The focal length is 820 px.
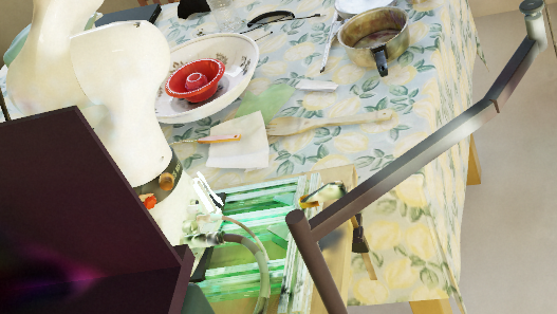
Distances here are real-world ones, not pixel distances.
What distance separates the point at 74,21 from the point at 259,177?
21.35 inches

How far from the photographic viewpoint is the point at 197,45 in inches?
80.65

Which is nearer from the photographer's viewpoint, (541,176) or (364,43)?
(364,43)

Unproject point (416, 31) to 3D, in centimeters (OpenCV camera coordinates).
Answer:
(31.5, -28.6, 186.8)

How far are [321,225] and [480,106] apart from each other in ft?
0.911

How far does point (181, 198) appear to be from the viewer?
4.402 feet

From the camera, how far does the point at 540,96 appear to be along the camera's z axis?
271.6 cm

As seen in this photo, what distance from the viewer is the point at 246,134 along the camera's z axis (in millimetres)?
1772

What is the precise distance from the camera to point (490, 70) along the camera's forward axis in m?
2.917

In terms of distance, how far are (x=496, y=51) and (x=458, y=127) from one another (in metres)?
1.969

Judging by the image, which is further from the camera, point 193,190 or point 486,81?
point 486,81

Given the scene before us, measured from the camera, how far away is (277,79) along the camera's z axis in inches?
75.18

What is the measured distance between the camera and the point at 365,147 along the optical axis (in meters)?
1.606

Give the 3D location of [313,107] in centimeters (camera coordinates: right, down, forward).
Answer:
(7.5, -10.7, 177.4)

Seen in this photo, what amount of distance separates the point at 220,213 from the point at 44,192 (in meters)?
0.486

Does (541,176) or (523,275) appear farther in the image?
(541,176)

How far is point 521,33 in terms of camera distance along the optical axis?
302.5 centimetres
